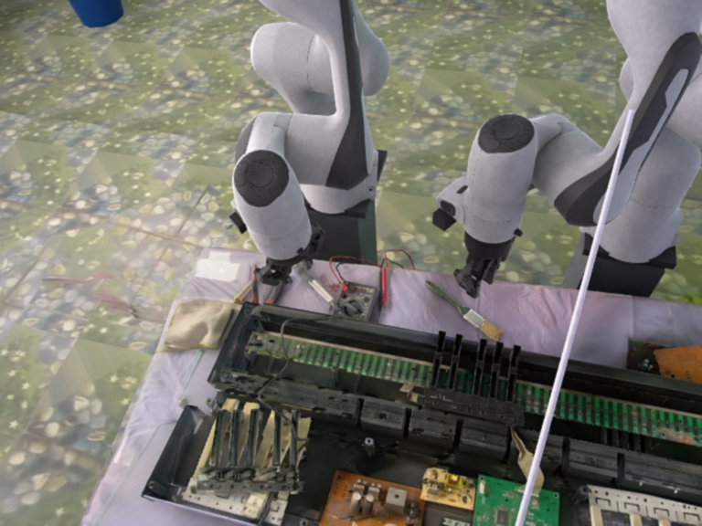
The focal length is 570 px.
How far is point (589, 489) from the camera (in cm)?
83.8
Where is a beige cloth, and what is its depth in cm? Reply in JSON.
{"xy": [210, 324], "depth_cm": 108.3}
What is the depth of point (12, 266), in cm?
202.4
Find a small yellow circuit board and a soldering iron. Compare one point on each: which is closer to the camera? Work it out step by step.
Small yellow circuit board: at (462, 491), depth ≈ 88.2 cm
Soldering iron: at (307, 276), depth ≈ 113.9 cm
Depths: 88.2 < 113.9
Answer: small yellow circuit board
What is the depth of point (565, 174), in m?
0.748
